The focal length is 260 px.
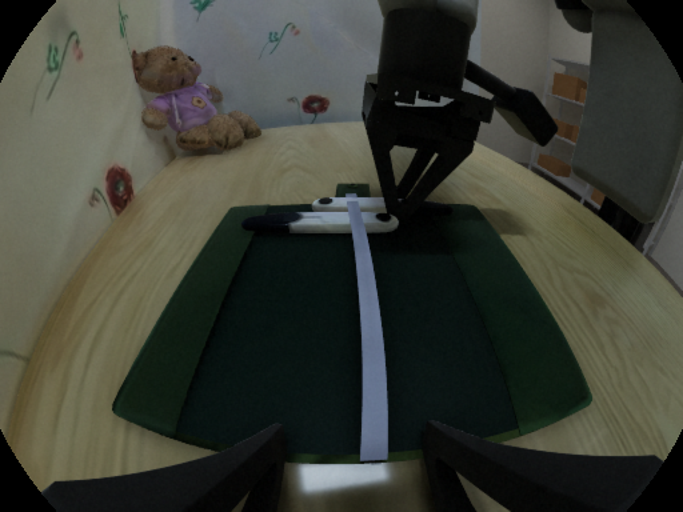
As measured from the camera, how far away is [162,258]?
17.0 centimetres

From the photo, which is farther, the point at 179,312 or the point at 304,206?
the point at 304,206

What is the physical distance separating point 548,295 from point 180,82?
56.9cm

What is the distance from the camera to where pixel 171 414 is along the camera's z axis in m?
0.080

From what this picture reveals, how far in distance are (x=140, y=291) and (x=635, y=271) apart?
17.19 inches

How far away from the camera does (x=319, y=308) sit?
0.132 m

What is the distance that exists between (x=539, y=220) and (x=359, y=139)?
0.315 m

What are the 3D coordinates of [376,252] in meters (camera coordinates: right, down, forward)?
(0.023, -0.002, 0.168)

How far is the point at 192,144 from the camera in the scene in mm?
380

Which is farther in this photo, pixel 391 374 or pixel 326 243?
pixel 326 243

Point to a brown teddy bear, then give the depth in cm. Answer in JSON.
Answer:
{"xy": [195, 134], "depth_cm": 37.2}

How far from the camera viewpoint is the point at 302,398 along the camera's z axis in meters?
0.095

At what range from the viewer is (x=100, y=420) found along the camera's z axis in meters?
0.071

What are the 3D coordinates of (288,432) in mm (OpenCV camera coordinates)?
(-20, 66, 82)

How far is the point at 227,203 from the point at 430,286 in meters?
0.198

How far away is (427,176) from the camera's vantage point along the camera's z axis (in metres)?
0.165

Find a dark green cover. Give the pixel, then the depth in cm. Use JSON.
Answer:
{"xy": [311, 300], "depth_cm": 13.7}

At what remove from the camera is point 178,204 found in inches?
9.52

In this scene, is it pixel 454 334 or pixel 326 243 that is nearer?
pixel 454 334
